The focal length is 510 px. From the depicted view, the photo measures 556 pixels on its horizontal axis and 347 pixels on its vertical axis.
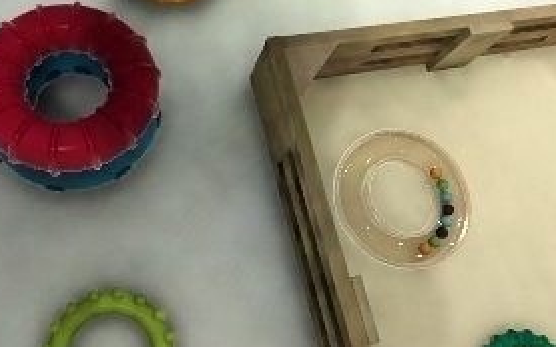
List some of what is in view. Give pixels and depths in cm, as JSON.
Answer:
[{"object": "clear ring", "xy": [450, 229], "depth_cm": 30.8}, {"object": "red toy", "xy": [53, 35], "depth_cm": 24.9}]

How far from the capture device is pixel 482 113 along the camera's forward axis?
36.4 centimetres

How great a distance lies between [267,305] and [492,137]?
19.2 cm

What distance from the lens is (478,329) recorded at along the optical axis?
1.051 feet

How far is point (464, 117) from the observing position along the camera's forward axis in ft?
1.179

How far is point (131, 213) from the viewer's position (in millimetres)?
287

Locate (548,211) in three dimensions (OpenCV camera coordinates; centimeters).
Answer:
(17.4, 2.3, 35.5)

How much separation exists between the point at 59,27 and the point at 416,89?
0.233 metres

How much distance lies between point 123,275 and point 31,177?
7.2cm

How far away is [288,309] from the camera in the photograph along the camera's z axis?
0.973 ft

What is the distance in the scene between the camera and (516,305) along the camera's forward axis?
0.331m

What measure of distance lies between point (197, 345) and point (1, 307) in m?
0.104

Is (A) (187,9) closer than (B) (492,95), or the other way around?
(A) (187,9)

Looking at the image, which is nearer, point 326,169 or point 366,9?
point 326,169

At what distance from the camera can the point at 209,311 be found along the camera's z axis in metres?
0.285

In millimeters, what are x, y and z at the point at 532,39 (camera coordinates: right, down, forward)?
(181, -97, 379)

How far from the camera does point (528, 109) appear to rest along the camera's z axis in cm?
37.5
